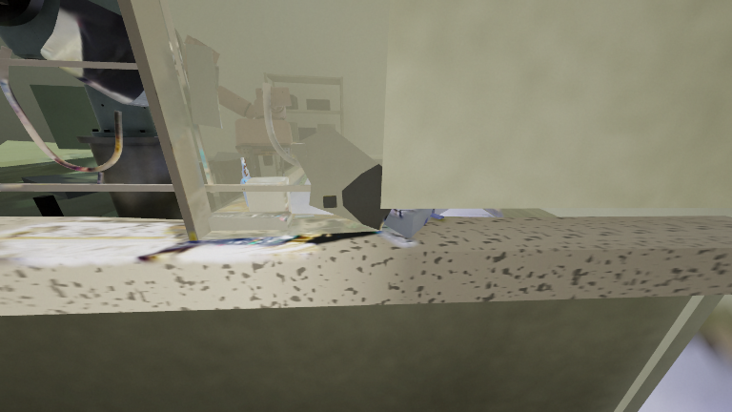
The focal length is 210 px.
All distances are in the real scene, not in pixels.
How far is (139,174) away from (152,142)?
88 millimetres

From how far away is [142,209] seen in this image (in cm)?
56.6

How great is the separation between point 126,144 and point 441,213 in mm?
785

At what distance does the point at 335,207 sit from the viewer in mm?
377

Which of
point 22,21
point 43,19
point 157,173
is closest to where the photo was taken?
point 22,21

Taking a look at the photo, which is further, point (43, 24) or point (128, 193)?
point (128, 193)

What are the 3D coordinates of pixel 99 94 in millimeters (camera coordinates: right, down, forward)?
(-619, -258, 491)

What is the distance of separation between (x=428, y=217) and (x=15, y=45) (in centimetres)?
85.8

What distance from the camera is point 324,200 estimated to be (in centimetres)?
37.0

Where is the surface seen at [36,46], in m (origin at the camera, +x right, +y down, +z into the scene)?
(-0.621, -0.301, 0.399)

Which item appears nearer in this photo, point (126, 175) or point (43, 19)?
point (43, 19)

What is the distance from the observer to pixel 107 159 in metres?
0.514

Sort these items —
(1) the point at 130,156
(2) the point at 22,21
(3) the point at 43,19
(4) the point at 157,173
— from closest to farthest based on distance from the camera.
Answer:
(2) the point at 22,21
(3) the point at 43,19
(1) the point at 130,156
(4) the point at 157,173

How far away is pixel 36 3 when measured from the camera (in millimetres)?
343

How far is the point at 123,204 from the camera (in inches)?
21.78

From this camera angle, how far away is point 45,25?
0.385m

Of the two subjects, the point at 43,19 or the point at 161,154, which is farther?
the point at 161,154

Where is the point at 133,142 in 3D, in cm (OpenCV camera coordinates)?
(-56.4, -15.4, 51.4)

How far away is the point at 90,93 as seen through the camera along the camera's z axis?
49.2 cm

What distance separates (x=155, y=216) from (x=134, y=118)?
0.256 meters

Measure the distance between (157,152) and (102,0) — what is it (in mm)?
302

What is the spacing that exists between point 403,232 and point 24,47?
79.4 centimetres

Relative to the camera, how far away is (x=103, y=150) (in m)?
0.506
